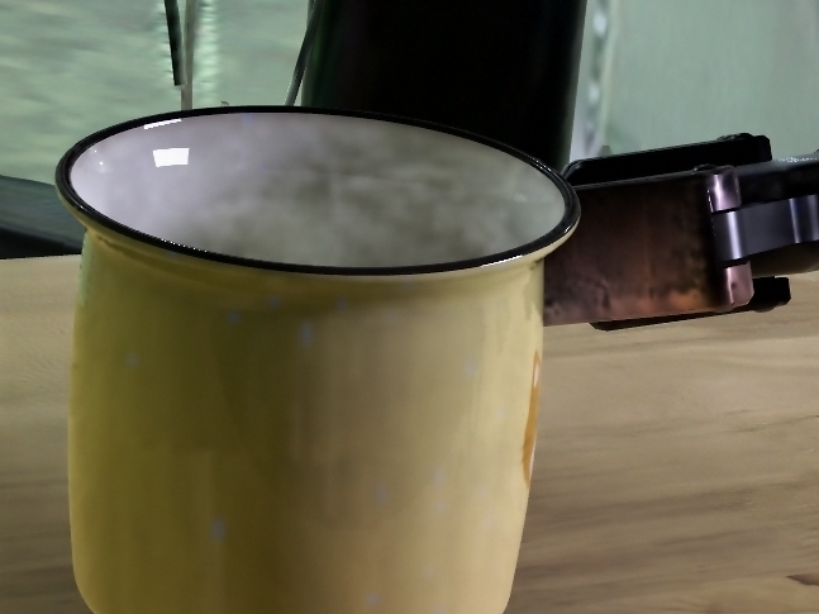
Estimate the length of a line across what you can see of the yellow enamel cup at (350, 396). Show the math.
Physical size: about 8.6 cm
Edges: (68, 396), (540, 396)
Size in the image = 540 - 68 = 472 px
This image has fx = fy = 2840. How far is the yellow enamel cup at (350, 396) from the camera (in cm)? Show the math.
Distance = focal length * physical size / size in the image = 2840 * 8.6 / 472 = 51.7 cm
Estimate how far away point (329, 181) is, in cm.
56.3
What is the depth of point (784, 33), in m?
2.48
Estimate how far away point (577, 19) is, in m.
2.08
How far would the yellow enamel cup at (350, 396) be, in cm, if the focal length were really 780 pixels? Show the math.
Distance = focal length * physical size / size in the image = 780 * 8.6 / 472 = 14.2 cm
